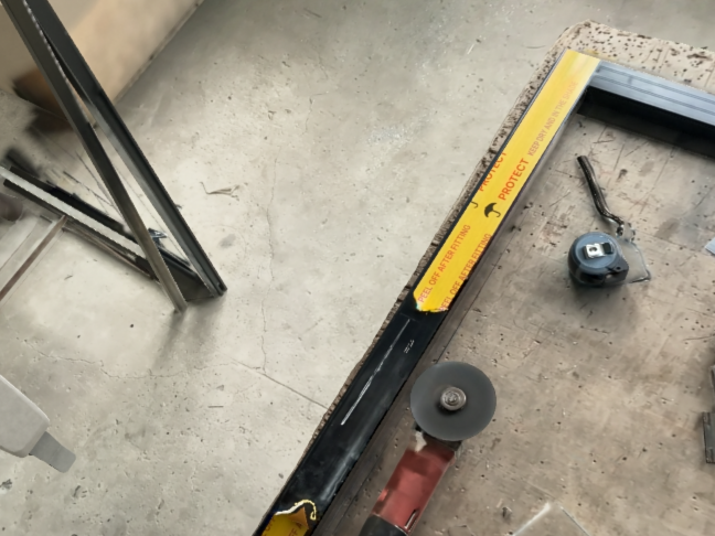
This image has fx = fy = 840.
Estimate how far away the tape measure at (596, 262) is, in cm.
111.0
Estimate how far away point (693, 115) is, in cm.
115.7
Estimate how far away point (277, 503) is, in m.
1.040
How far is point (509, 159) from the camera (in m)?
1.176
